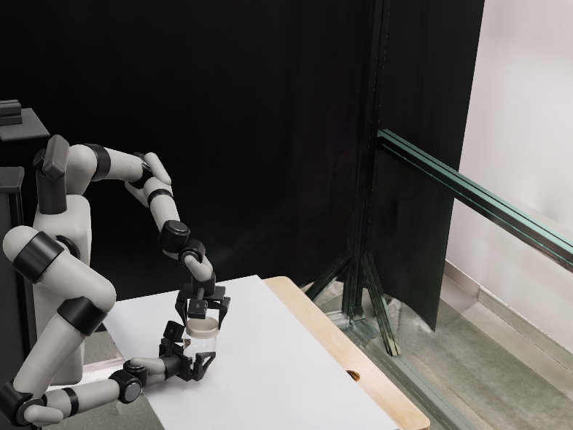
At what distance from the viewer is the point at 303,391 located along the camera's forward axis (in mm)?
2204

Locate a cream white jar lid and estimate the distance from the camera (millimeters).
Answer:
(198, 330), 2179 millimeters

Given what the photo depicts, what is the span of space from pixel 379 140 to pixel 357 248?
45.3 cm

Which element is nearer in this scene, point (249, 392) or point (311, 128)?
point (249, 392)

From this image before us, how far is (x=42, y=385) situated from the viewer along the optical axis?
182.3 cm

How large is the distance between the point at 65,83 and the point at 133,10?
1.115ft

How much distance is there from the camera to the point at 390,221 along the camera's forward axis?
12.700 ft

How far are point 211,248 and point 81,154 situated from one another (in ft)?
5.454

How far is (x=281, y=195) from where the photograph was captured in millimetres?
3736

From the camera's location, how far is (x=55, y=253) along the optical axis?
182.2 cm

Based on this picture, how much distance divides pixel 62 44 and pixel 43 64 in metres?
0.098

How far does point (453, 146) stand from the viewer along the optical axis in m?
3.426

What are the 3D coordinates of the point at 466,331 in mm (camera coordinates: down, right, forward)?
(486, 749, 3753)

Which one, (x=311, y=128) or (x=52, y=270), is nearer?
(x=52, y=270)

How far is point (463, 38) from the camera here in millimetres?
3261

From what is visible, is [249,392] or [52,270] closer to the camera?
[52,270]

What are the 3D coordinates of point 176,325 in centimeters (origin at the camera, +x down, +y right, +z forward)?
(26.2, -26.2, 214.0)

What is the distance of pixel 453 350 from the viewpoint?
11.866 feet
